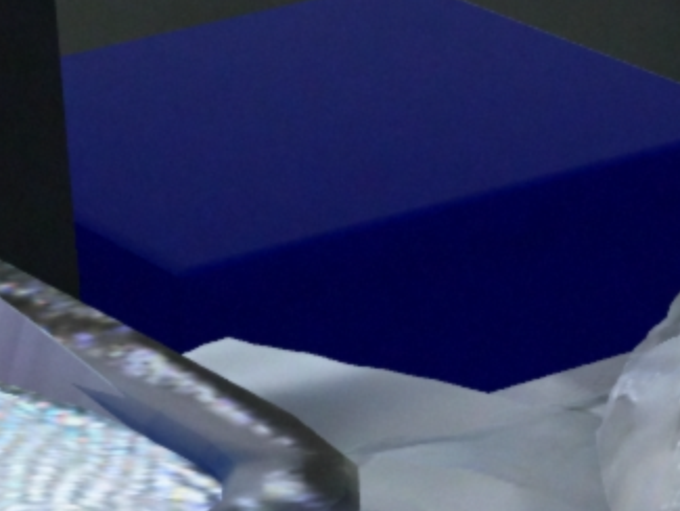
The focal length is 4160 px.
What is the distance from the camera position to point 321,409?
121.9 cm

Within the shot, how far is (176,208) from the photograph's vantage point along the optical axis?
63.80 inches

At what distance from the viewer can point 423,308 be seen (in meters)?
1.613

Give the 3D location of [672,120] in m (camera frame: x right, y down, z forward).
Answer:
(0.135, -0.055, 1.689)

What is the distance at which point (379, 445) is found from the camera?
3.882 feet

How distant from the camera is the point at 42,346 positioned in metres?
0.648

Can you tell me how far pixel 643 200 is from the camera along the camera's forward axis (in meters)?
1.656

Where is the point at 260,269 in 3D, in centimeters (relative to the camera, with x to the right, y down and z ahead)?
(-3.0, 0.5, 156.8)

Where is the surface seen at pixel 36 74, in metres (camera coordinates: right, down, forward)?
(-0.098, -0.058, 1.338)

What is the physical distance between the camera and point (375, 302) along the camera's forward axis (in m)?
1.601

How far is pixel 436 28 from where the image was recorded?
1830 millimetres

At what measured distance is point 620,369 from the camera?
1.258 metres
